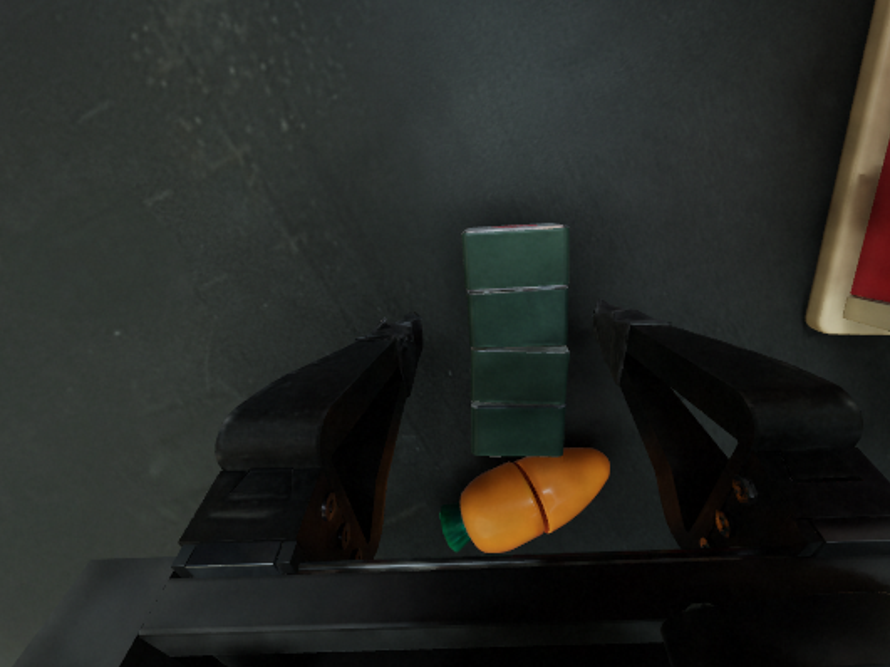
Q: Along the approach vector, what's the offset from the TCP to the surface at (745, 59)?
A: Along the tool axis, the surface at (745, 59) sits beyond the tool tip by 64 millimeters.
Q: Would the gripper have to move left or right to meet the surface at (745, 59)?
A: To bring the tool in line with the surface at (745, 59), nudge it right.
